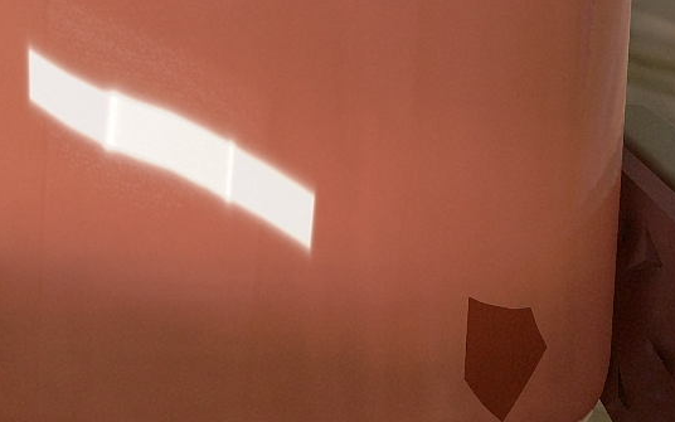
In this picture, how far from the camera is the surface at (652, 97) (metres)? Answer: 0.171 metres from the camera.
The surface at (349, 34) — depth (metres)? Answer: About 0.039 metres from the camera.
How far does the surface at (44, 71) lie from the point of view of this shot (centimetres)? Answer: I'd say 4.0 centimetres.
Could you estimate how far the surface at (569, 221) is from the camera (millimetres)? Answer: Approximately 44 millimetres.
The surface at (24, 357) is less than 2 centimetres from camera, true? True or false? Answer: false
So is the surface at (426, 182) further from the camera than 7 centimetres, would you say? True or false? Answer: false
